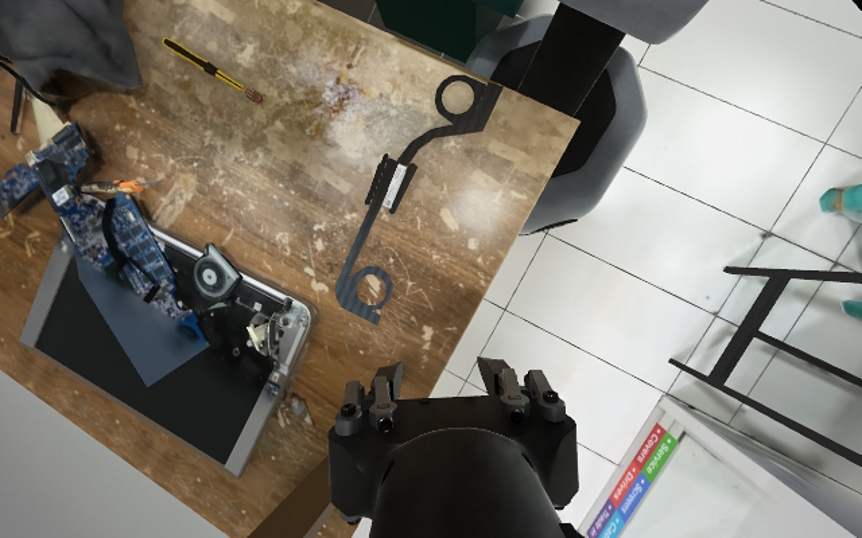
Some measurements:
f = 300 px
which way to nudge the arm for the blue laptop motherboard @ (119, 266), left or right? left
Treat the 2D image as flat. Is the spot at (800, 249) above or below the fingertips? above
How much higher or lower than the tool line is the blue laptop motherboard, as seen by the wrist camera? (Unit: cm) up 7.5
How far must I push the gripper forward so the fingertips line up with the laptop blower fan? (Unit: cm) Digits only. 10.0
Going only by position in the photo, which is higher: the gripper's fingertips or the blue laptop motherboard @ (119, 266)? the blue laptop motherboard @ (119, 266)
